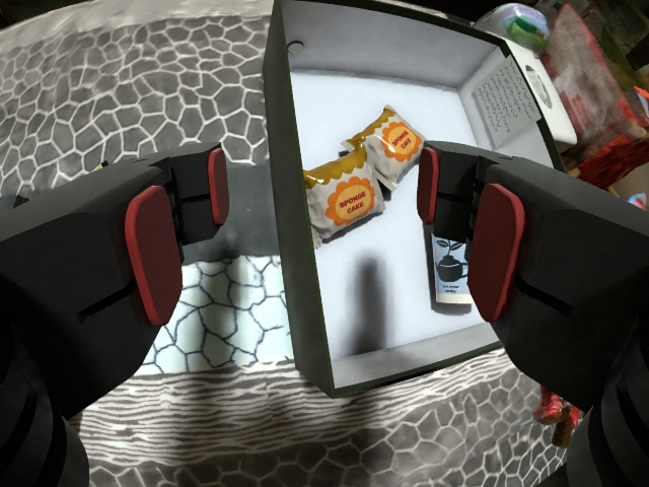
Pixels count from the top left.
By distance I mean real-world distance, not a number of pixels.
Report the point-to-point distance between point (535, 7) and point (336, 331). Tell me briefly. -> Estimated: 1.992 m.
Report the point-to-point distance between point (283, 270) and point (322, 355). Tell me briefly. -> Estimated: 0.122 m.
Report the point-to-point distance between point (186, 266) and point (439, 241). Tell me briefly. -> Estimated: 0.239 m.
